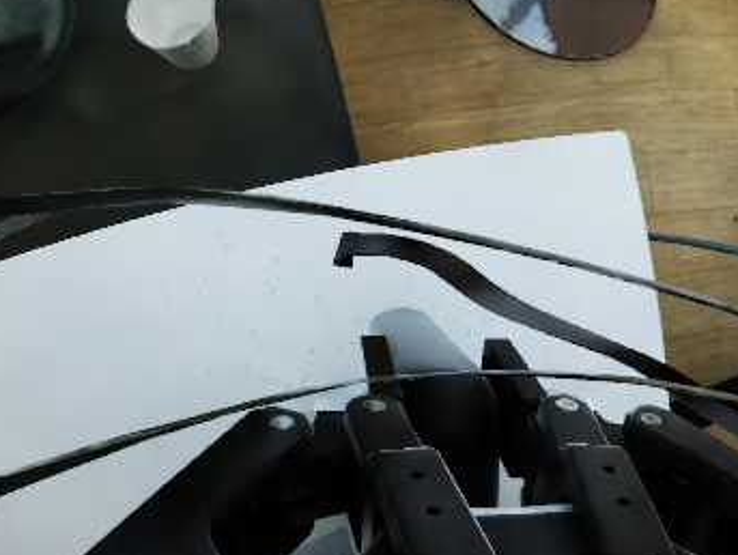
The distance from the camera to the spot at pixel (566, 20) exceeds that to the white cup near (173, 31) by 577 mm.
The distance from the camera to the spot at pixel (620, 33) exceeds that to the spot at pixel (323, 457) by 1136 mm.
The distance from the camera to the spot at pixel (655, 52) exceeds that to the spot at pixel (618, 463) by 1175 mm.
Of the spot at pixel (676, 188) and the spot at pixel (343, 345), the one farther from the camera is the spot at pixel (676, 188).
